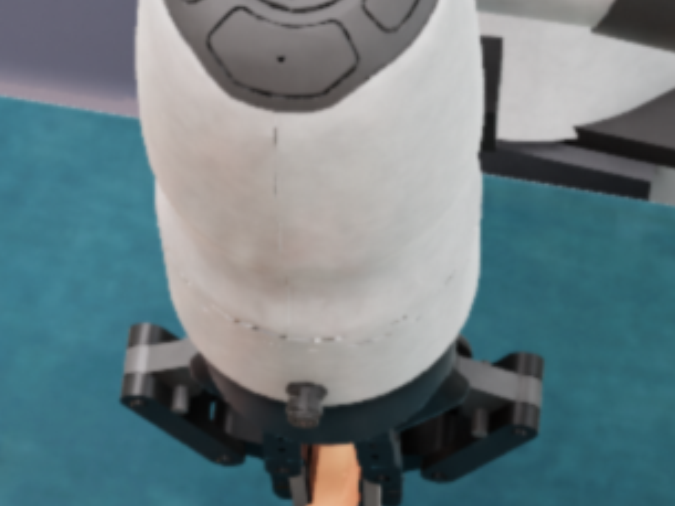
I want to know how far pixel (596, 144) is from the camera. Answer in metres. Number only.
1.29
Farther one, pixel (667, 405) or pixel (78, 69)?
pixel (78, 69)
Which is the far one, pixel (587, 166) or pixel (209, 193)?
pixel (587, 166)
